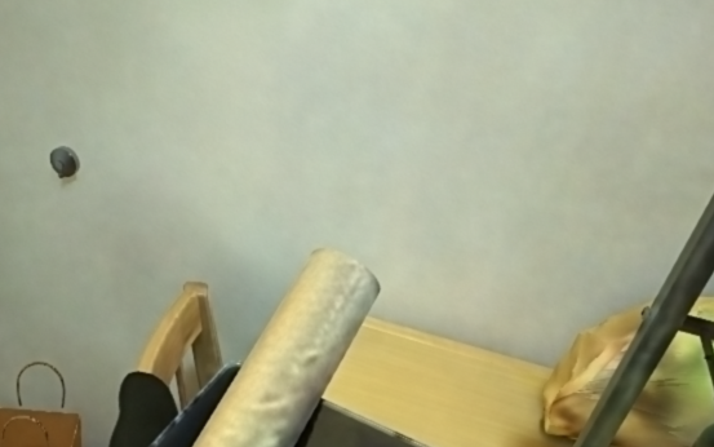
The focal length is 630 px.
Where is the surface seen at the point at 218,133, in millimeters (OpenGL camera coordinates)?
(-212, 135, -946)

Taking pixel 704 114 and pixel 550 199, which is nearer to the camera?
pixel 704 114

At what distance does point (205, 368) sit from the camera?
0.898 meters

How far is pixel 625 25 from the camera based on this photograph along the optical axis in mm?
788

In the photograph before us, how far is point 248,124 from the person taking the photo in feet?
3.052

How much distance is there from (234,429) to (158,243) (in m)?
0.821

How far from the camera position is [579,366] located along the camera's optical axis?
85.8cm

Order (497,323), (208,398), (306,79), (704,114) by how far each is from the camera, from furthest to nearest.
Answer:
(497,323), (306,79), (704,114), (208,398)

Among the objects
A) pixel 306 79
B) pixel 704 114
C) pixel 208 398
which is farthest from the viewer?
pixel 306 79

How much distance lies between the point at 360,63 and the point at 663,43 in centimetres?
33.7

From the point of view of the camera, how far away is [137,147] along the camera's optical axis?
98.6 cm

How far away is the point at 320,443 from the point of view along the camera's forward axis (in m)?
0.358

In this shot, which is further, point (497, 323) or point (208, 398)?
point (497, 323)

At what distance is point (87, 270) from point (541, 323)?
31.11 inches

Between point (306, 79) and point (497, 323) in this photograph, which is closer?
point (306, 79)

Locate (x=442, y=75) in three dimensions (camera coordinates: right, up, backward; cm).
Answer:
(10.0, 18.4, -84.9)

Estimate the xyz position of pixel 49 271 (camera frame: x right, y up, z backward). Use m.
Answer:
(-0.602, -0.093, -1.151)

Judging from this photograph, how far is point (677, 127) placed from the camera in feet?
2.709

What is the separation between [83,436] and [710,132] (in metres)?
1.310

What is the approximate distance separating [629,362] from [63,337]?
1.145 meters

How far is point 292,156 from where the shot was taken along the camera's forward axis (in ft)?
3.081

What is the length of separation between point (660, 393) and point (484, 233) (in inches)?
11.28

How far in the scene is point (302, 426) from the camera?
0.319 metres
